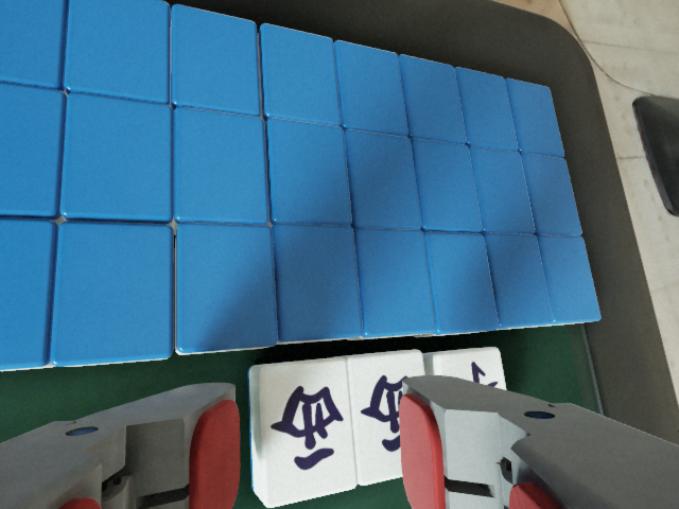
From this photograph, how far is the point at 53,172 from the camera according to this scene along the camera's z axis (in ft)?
0.450

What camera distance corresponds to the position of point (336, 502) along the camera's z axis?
16.8 cm

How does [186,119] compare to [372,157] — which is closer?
[186,119]

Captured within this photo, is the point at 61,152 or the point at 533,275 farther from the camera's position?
the point at 533,275

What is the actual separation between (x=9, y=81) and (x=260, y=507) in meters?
0.171

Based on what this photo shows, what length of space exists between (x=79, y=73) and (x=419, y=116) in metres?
0.141

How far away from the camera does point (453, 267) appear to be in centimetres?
19.0

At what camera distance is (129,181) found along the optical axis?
5.73 inches

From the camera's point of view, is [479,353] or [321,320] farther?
[479,353]

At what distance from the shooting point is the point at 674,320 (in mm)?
1507

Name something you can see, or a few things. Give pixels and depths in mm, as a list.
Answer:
- tile [220, 55]: 170 mm

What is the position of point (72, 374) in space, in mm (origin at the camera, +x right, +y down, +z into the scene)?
(-91, 41, 144)

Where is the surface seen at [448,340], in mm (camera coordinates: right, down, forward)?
(53, 42, 206)

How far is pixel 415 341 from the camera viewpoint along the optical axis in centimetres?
19.8

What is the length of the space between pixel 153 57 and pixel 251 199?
0.212 feet

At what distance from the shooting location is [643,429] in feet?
0.744

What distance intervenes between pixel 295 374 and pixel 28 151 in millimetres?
114

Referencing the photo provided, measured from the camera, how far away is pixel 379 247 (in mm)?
177
